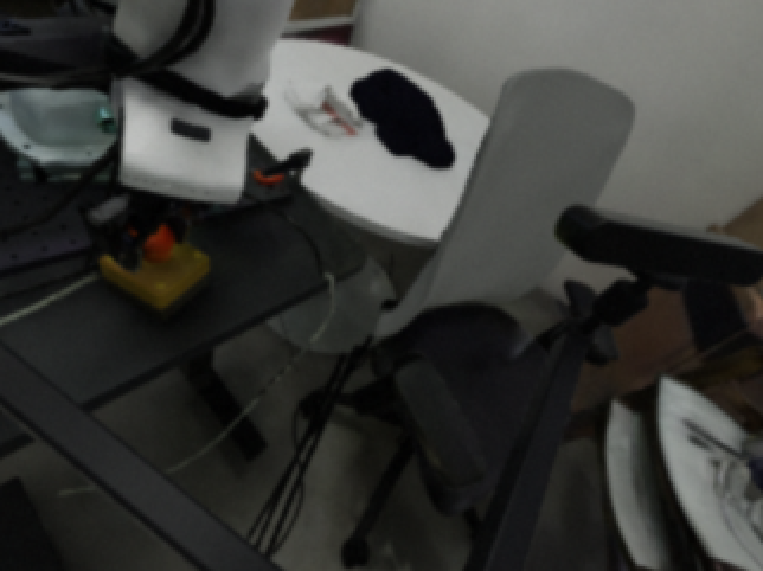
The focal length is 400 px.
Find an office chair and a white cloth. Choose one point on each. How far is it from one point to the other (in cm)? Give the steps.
Office chair: at (477, 406), depth ≈ 91.1 cm
White cloth: at (325, 112), depth ≈ 93.3 cm
Difference in the image plane ≈ 77.0 cm
Depth difference = 93.3 - 91.1 = 2.2 cm
Total distance = √(difference in the image plane² + depth difference²) = √(77.0² + 2.2²) = 77.0 cm
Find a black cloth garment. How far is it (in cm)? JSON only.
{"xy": [399, 103], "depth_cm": 103.6}
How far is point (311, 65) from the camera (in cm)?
113.3
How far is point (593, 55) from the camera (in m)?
1.374
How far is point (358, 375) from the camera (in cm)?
138.9
